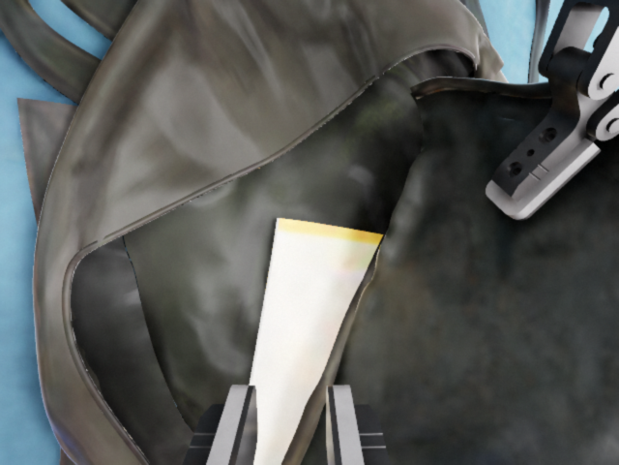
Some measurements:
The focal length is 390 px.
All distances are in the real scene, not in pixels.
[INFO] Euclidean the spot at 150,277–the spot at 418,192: 5.7 inches.
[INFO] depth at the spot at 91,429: 6.6 inches.
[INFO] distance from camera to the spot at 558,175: 5.6 inches.
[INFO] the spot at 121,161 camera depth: 6.6 inches.
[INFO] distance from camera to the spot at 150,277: 7.4 inches.
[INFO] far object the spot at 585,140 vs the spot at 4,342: The spot at 4,342.
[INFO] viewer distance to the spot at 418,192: 8.2 inches.
